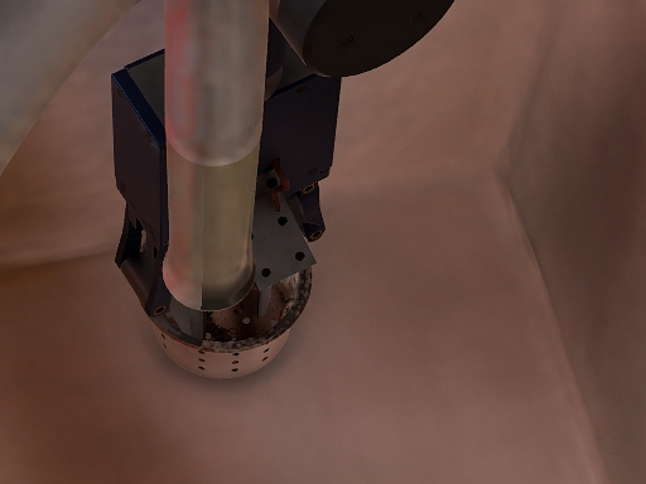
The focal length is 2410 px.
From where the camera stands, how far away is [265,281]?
977 millimetres

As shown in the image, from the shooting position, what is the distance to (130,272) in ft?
3.39

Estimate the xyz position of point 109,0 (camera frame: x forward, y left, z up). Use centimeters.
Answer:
(36.7, 3.3, 3.7)

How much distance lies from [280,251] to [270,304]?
13.6cm

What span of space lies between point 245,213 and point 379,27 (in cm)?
27.2

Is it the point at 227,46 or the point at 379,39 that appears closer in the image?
the point at 227,46

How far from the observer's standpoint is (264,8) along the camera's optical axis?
1.477 ft

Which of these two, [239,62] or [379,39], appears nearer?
[239,62]

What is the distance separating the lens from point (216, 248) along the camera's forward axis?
518mm

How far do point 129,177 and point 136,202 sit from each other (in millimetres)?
12

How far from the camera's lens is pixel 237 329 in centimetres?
110.7

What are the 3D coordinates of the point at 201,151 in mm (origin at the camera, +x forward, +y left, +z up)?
(483, 24, 18)

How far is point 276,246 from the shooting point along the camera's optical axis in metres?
0.98

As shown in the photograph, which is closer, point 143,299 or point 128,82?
point 128,82

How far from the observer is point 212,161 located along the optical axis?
19.14 inches

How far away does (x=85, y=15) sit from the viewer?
1.186 feet

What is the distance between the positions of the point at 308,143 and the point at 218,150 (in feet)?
1.61

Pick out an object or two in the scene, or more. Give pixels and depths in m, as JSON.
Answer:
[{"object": "sink tap", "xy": [206, 269], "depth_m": 0.525}]
